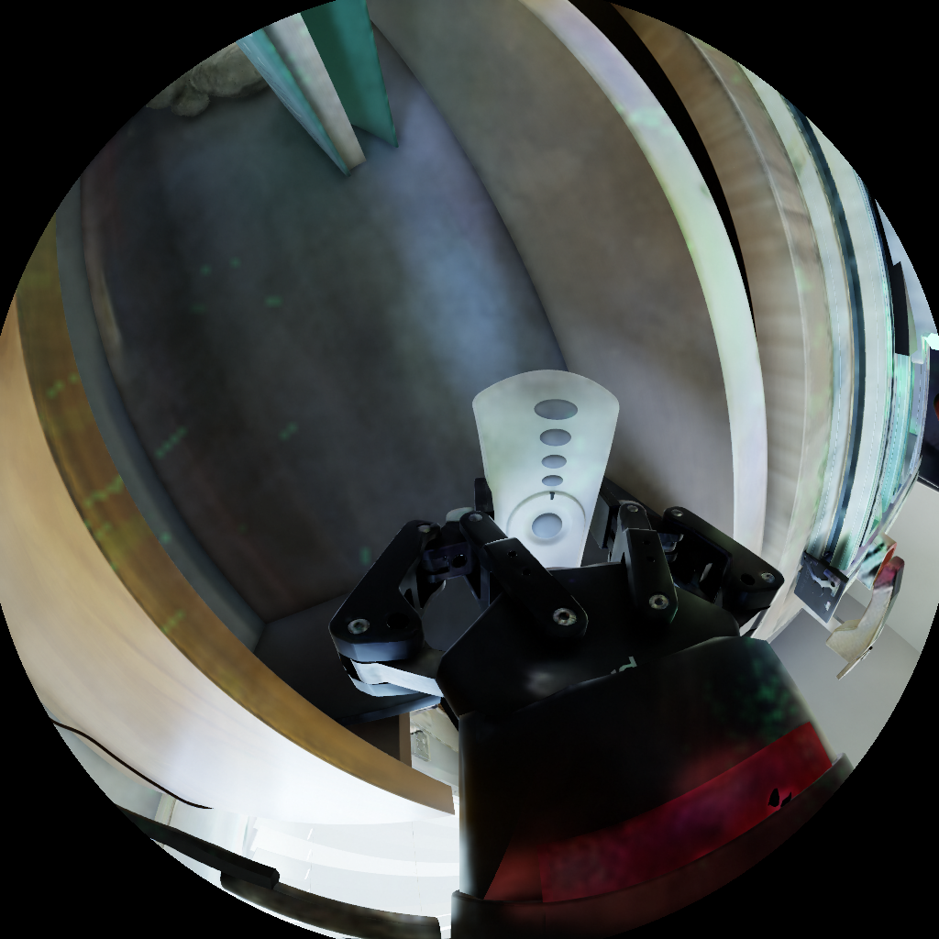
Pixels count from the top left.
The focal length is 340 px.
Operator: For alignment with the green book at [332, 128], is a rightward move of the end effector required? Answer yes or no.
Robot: no
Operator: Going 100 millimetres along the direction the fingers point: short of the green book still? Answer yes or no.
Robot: no
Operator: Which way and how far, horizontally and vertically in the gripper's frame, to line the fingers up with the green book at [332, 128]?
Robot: 128 millimetres to the left / 244 millimetres up
